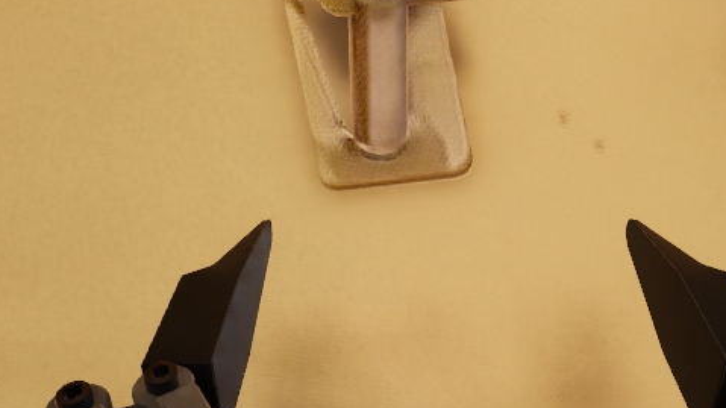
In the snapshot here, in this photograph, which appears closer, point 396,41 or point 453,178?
point 396,41

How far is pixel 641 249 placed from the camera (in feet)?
0.56

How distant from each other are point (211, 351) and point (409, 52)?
0.22 meters

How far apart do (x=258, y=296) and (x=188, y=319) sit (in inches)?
1.25

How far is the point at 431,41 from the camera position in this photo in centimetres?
32.4

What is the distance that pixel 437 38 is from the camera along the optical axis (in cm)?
32.4

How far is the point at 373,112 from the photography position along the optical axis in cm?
28.6

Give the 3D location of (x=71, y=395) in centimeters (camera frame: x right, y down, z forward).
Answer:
(-4.6, 3.0, 12.1)

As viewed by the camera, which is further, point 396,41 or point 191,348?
point 396,41

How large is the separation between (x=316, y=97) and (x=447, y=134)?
0.06m

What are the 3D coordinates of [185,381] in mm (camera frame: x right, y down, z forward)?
(-29, 29, 124)

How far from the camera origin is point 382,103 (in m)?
0.28

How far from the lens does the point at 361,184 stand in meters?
0.31

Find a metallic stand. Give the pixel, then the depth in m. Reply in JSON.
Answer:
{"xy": [397, 112], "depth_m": 0.288}

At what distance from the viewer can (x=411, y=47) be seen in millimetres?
324

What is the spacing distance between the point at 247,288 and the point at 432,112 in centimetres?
17.3

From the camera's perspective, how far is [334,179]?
0.31 m

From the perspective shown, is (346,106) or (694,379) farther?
(346,106)
